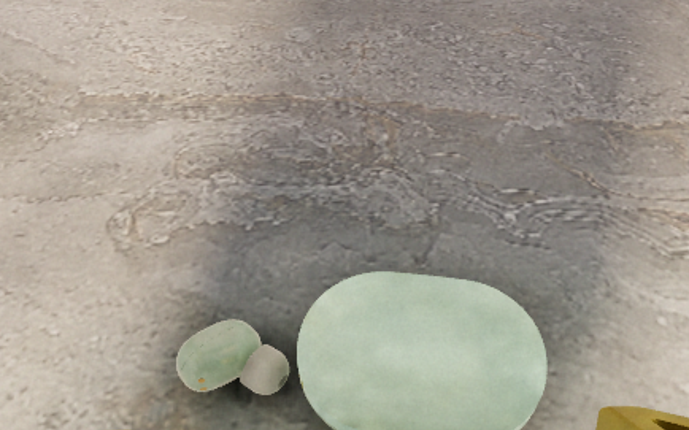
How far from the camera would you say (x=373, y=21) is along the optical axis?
23.3 cm

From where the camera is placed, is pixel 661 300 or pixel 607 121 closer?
pixel 661 300

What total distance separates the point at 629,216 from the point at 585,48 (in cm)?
8.2

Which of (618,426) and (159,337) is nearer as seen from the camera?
(618,426)

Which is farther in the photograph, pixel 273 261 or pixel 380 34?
pixel 380 34

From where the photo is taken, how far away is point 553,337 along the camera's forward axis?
0.152 metres

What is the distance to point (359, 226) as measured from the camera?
177mm

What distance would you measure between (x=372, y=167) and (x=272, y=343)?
0.069 meters

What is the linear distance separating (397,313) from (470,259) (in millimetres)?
47

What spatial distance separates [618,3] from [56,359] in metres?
0.250

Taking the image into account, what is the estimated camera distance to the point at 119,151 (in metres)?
0.200

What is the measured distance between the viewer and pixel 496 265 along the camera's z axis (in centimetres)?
16.6

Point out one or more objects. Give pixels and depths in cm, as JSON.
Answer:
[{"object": "light green charging case", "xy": [443, 345], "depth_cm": 12.5}, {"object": "light green earbud", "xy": [204, 359], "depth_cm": 13.9}]

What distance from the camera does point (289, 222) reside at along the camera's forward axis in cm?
17.9

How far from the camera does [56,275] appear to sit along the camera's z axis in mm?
174

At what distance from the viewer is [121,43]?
23.2 centimetres

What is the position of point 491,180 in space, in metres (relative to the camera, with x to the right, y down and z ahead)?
(0.050, -0.012, 0.184)

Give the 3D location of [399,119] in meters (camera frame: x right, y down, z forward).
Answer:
(0.021, -0.035, 0.201)
